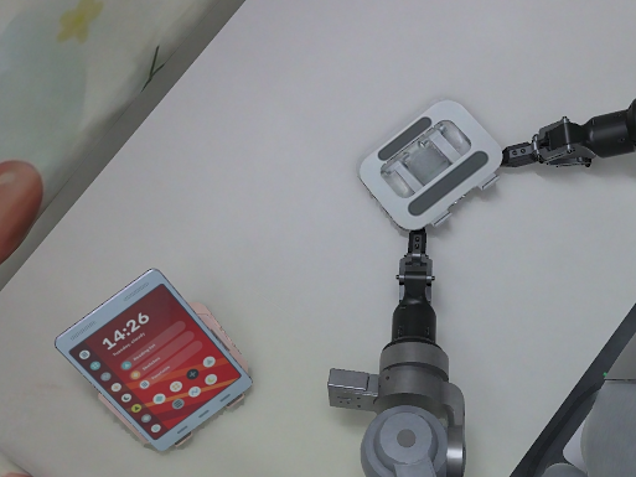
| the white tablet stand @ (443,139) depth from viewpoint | 1.29 metres |
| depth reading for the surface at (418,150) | 1.30 metres |
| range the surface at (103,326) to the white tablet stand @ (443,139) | 0.45 metres |
